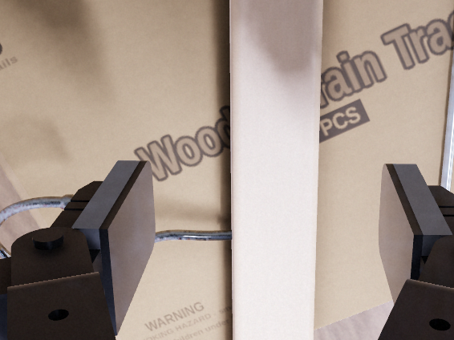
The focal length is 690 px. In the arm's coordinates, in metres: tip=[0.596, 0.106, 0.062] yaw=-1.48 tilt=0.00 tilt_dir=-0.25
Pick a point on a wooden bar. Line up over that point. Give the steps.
Wooden bar: pixel (281, 69)
Spot straight below the gripper: (270, 140)
Error right in the image ≈ 0.003 m
Error up in the image ≈ 0.021 m
Image right, in the arm's axes = (cos(yaw), sin(yaw)) = (cos(-1.48), sin(-1.48)) = (0.091, -0.996)
Image up, in the arm's axes = (-sin(yaw), cos(yaw)) = (0.996, 0.091)
Move = error right * image right + error up * image up = 0.003 * (0.091, -0.996) + 0.021 * (0.996, 0.091) = (0.021, -0.001) m
New position = tip + move = (0.596, 0.106) + (0.021, -0.001) = (0.617, 0.105) m
Distance to move = sqrt(0.021^2 + (-0.001)^2) = 0.021 m
Lined up to begin with (within 0.02 m)? 0.021 >= 0.02, so no
